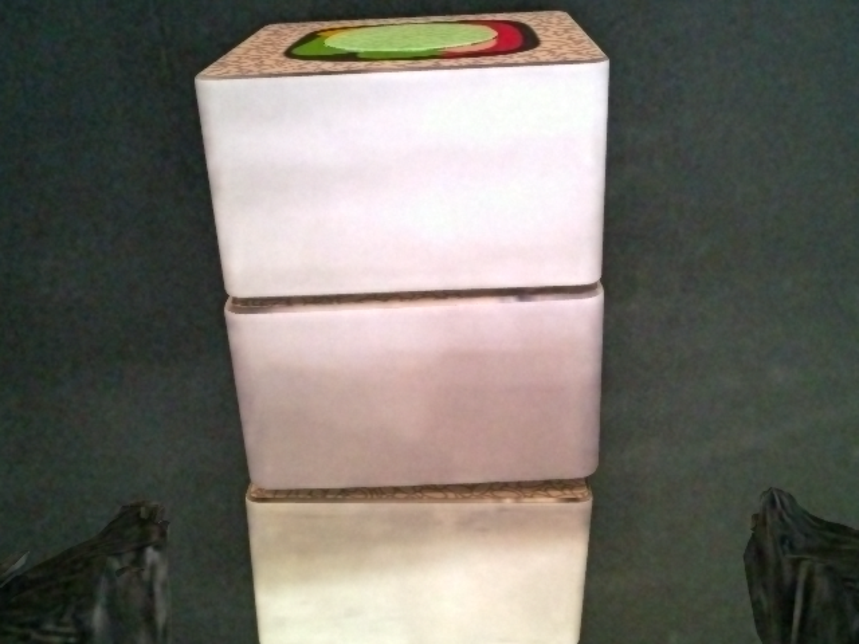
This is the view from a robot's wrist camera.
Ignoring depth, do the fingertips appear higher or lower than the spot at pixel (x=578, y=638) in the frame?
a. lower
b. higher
b

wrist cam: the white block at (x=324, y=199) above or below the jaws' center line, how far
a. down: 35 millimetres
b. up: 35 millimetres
b

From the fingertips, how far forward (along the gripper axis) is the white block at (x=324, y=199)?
5 millimetres

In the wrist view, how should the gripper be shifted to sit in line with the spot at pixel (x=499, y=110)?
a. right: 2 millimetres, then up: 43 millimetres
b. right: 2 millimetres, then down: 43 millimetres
a

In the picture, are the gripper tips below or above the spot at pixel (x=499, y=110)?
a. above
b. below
b

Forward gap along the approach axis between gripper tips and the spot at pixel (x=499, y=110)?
6 millimetres

